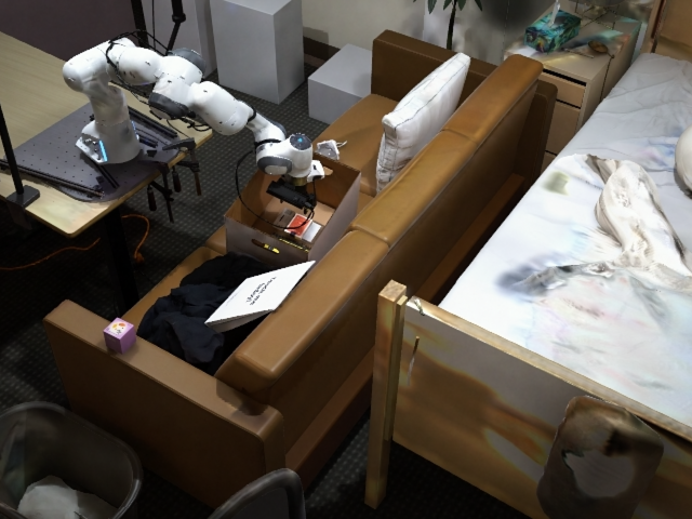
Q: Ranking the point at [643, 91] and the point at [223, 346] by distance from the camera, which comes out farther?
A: the point at [643, 91]
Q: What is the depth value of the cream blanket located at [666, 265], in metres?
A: 2.70 metres
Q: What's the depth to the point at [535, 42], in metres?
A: 3.53 metres
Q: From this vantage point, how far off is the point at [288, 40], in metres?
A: 4.40 metres
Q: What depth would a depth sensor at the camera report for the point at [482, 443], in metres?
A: 2.38 metres
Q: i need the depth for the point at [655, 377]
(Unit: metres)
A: 2.45 metres
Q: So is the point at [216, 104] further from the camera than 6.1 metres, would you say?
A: nope
